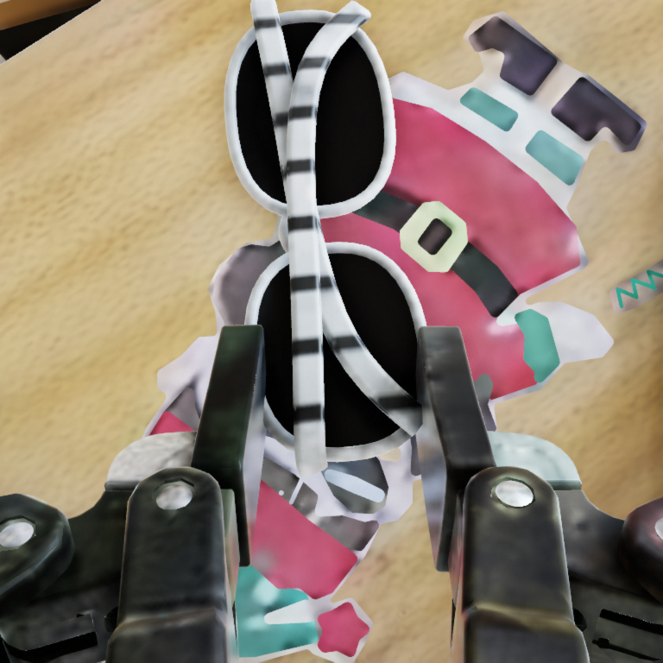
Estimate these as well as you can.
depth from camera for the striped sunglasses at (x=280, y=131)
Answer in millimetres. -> Approximately 144 mm.
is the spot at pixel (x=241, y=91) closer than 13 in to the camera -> Yes.
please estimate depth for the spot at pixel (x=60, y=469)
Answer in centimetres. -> Approximately 17.8 cm.
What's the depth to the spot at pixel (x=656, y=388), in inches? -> Roughly 7.1 in from the viewpoint.
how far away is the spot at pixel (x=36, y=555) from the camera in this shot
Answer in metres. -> The depth is 0.089 m.
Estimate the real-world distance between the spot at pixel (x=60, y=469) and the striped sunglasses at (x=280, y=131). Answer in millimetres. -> I'd say 93 mm.
